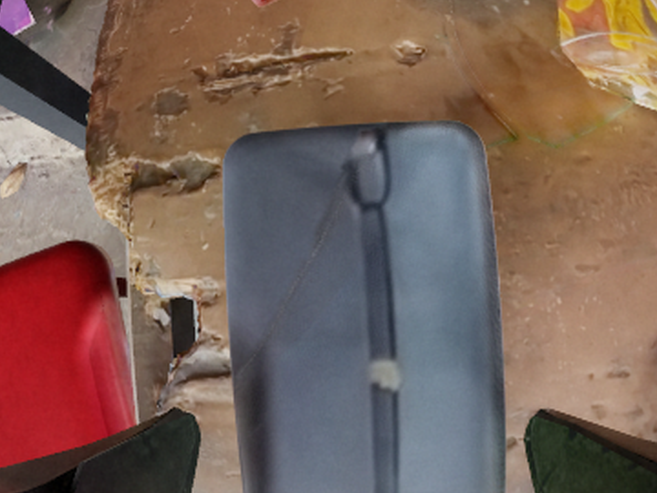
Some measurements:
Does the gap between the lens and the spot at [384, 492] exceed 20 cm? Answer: no
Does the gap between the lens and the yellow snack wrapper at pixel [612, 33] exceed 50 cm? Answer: no
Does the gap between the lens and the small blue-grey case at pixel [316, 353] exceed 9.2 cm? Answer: yes
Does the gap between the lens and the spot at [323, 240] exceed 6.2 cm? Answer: yes
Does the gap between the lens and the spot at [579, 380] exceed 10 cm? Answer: yes
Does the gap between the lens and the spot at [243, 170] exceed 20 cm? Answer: no
